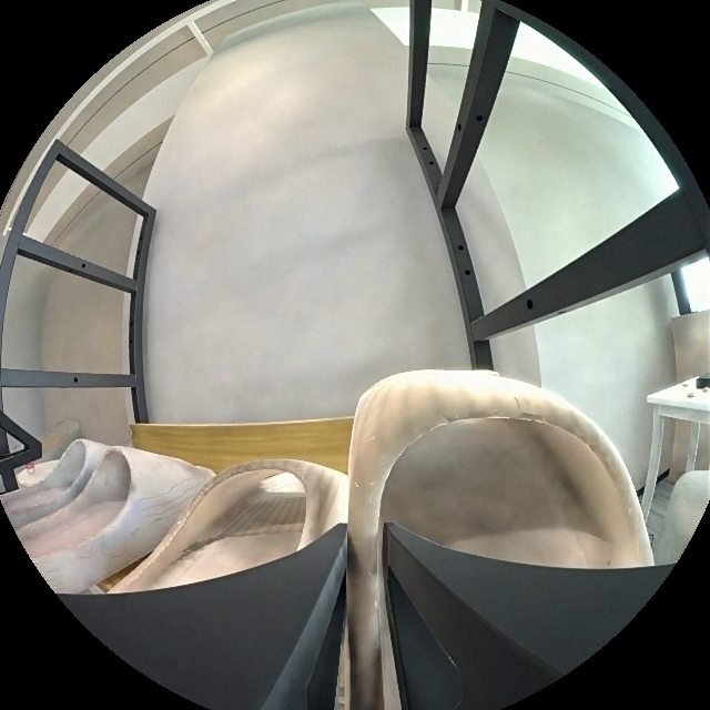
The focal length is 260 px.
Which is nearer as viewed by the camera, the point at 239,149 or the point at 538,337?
the point at 239,149

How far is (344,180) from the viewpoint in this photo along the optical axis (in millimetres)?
359

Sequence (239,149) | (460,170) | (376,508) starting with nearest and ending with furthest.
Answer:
1. (376,508)
2. (460,170)
3. (239,149)

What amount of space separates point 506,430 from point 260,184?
19.60 inches

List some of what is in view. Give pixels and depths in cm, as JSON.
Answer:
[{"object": "desk", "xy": [650, 397], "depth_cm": 52.1}, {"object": "shoe rack", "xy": [614, 275], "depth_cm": 7.3}]

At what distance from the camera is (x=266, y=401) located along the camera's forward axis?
0.36 m

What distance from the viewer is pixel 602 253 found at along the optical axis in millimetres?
77

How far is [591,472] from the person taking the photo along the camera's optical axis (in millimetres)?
64

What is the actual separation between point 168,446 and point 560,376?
1290 mm

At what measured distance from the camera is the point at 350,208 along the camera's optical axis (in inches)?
13.97

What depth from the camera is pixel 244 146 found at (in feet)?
1.30

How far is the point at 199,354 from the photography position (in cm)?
37.8

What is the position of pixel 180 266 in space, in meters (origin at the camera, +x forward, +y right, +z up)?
(0.395, -0.323, 0.163)

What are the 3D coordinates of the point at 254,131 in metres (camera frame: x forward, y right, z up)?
(0.397, -0.217, 0.483)

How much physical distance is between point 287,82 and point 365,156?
1.361ft

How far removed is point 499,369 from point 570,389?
933mm

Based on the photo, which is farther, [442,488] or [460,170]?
[460,170]

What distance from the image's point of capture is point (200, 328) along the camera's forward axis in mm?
380
